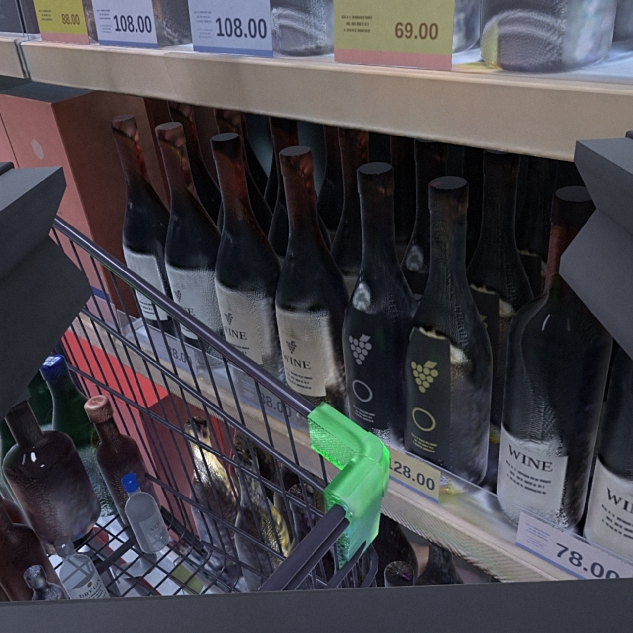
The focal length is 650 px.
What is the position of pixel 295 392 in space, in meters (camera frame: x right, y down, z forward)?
(-0.016, 0.059, 0.503)

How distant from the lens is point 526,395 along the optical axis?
504mm

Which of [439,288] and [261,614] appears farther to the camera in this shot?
[439,288]

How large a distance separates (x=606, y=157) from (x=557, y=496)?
0.516m

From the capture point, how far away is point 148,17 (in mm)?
565

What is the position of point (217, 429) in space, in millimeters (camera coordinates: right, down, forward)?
(-178, 202, 1170)

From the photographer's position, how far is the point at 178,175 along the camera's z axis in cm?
72.5

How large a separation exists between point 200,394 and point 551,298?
1.031 feet

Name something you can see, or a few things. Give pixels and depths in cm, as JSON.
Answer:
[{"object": "grey wire shopping cart", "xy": [341, 528], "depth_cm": 42.3}, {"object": "dark round bottle", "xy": [61, 475], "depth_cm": 62.8}]

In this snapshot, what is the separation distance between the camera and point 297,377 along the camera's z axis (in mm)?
693

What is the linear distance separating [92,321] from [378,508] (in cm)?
40.5

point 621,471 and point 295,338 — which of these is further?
point 295,338

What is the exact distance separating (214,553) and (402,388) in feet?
2.126

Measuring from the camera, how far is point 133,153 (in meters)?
0.769

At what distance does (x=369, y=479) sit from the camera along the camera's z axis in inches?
17.23

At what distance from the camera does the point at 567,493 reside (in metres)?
0.544

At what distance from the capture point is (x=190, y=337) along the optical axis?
817 millimetres

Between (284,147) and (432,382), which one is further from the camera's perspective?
(284,147)
